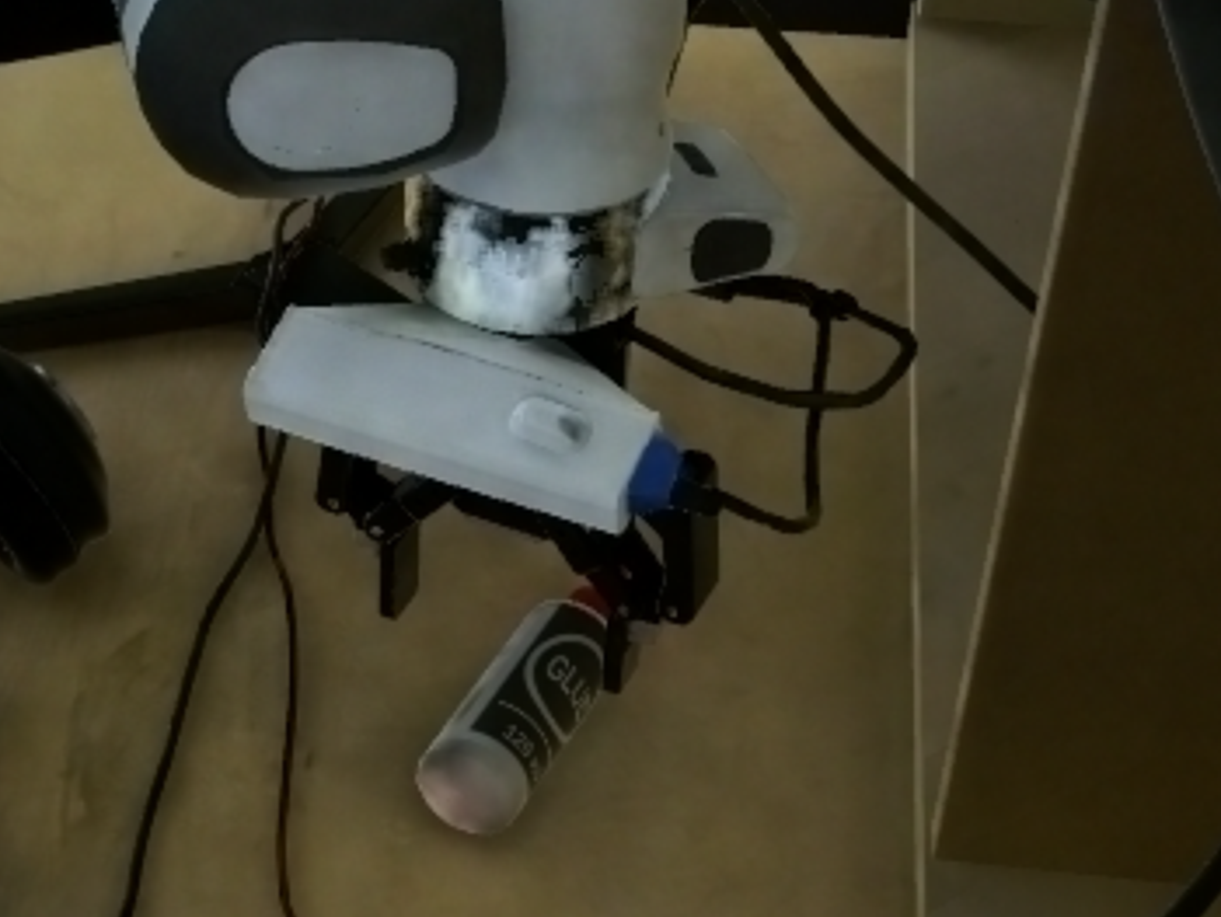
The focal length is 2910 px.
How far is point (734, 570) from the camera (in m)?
1.210
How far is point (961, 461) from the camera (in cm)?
123.6
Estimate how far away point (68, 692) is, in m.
1.151
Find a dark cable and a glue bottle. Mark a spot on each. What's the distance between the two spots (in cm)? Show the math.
Dark cable: pixel (992, 263), depth ≈ 104.7 cm
Glue bottle: pixel (507, 730), depth ≈ 108.1 cm
Gap in the image plane ≈ 24.2 cm
Depth gap = 108.1 − 104.7 = 3.4 cm
Straight-line distance = √(gap in the image plane² + depth gap²) = √(24.2² + 3.4²) = 24.4 cm
